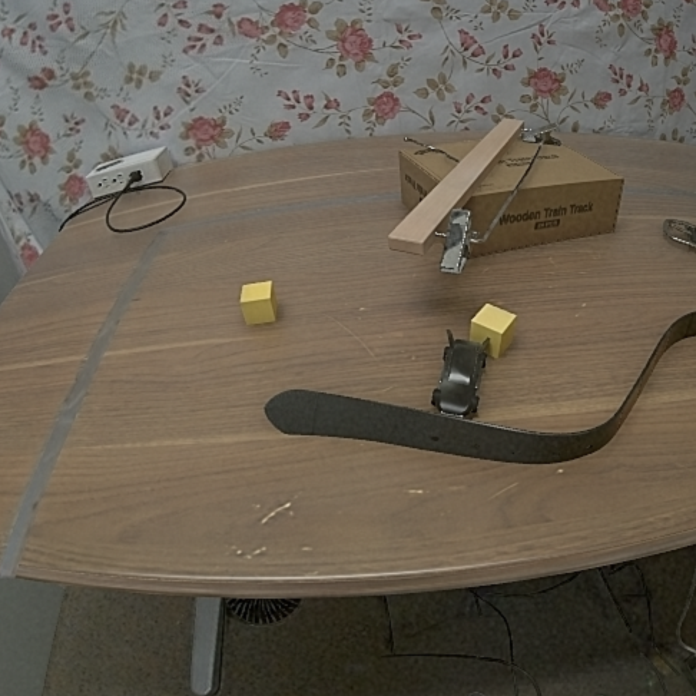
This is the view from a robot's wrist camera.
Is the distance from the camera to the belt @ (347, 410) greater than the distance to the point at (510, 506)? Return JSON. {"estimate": true}
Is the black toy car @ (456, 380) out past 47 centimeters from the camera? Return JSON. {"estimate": false}
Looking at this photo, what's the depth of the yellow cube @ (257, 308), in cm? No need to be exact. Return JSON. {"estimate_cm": 39}
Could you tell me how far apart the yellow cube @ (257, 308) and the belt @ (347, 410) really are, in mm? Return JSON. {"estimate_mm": 136}
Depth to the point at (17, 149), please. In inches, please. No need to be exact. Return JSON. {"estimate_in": 27}
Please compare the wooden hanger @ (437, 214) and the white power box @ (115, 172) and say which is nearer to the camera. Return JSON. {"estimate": "wooden hanger"}
